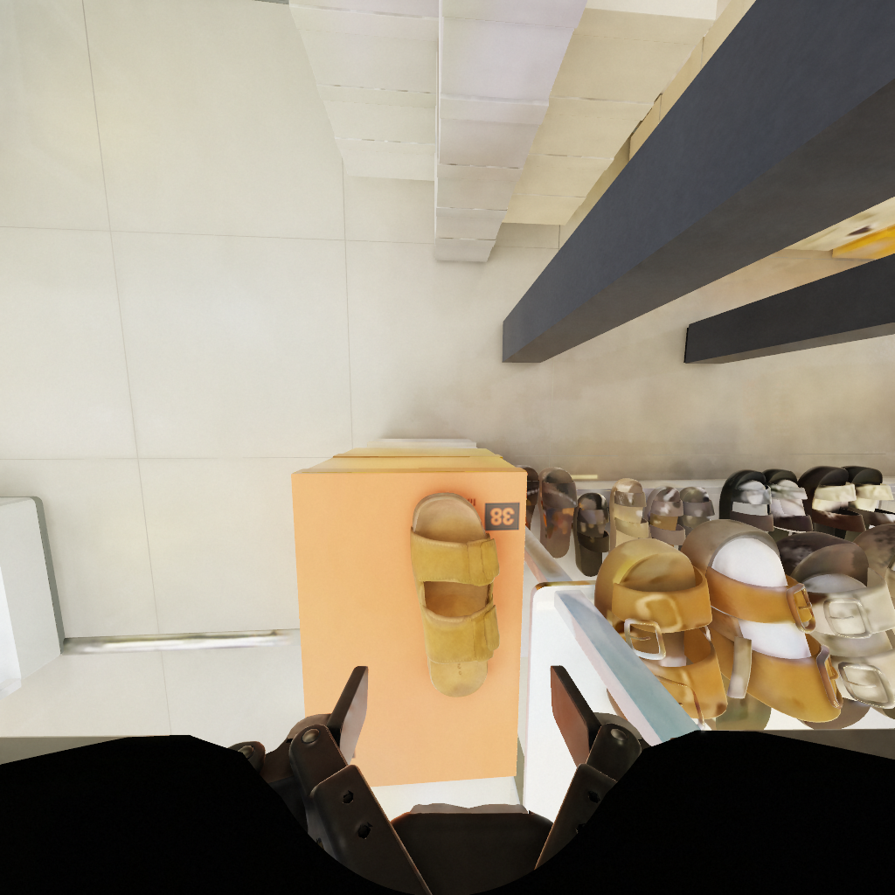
What is the forward (approach-axis) distance from the jaw tips to the spot at 408,690? about 245 mm
Estimate the straight-line distance from the gripper tips to the spot at 539,635. about 266 mm
Can you tell me the distance from the gripper's fingers to the spot at 679,110? about 449 mm
which way to nudge the arm for the spot at 408,690, left or right left
Self-check: in my camera frame, up or down to aim at the spot at 408,690? down
